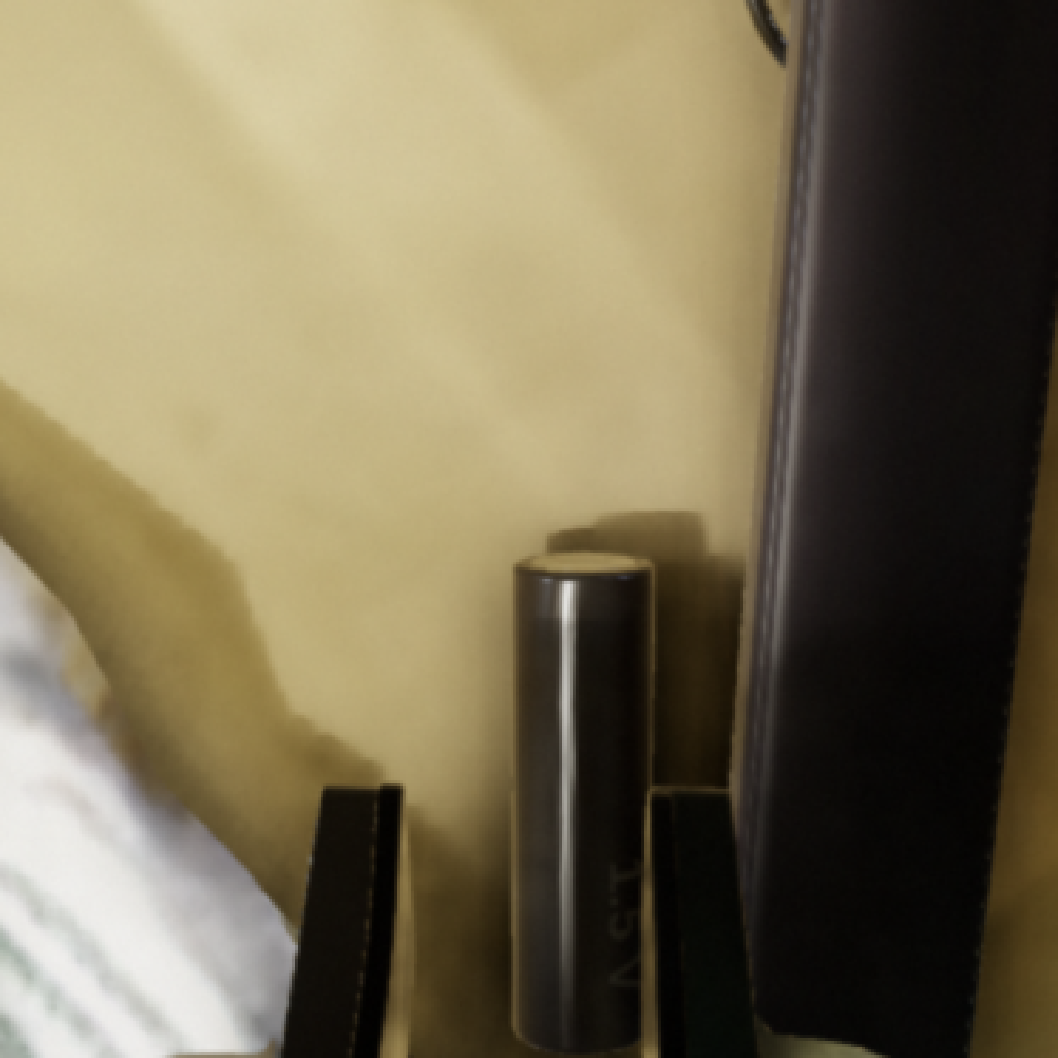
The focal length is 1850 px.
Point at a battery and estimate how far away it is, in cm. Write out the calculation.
Position in the image: (557, 721)
Endpoints: (584, 553), (584, 1055)
Size in the image = 1055 - 553 = 502 px
Physical size ≈ 5.0 cm
Depth = focal length × physical size / size in the image = 1850 × 5.0 / 502 = 18.4 cm
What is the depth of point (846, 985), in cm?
18.4
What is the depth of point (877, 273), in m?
0.167
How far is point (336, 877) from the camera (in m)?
0.141
